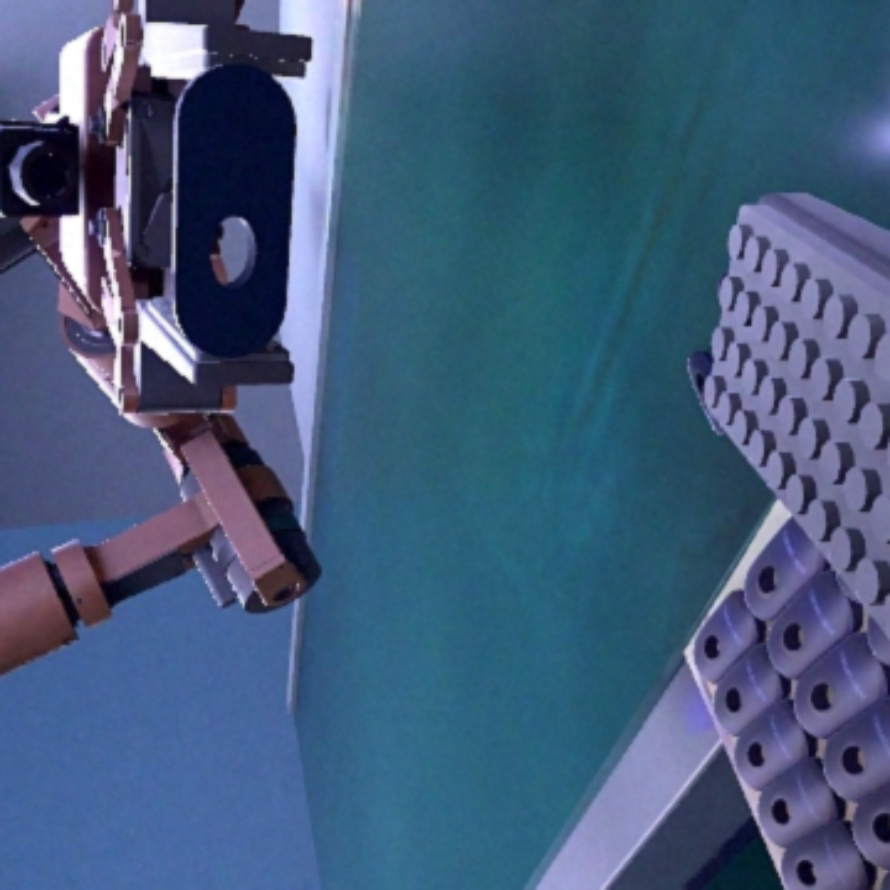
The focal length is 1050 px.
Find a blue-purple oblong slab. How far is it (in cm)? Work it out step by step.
Pixel: (829, 616)
Edge pixels: (791, 601), (829, 649)
Size in the image = sqrt((829 - 791)^2 + (649 - 601)^2) = 61 px
True size: about 2.2 cm
Distance from the camera = focal length * true size / size in the image = 1050 * 2.2 / 61 = 37.9 cm
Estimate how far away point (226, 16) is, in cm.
26.0
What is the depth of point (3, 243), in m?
0.487
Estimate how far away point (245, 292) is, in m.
0.211
